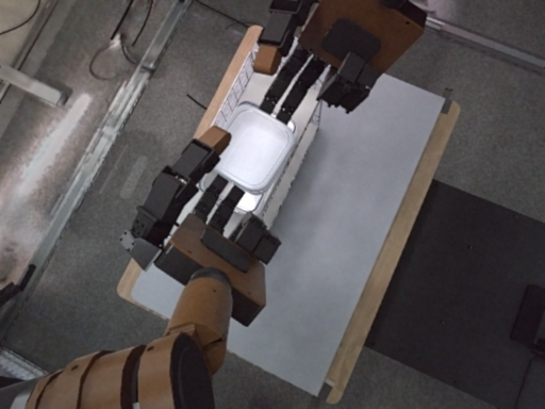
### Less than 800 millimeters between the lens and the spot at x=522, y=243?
No

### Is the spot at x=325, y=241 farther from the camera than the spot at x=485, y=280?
No

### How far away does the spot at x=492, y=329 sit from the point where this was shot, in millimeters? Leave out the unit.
1100

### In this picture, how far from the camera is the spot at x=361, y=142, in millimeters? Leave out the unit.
977

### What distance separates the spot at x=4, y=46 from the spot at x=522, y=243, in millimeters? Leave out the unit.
2255

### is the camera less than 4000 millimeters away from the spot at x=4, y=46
Yes

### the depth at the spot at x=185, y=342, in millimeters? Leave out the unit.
266

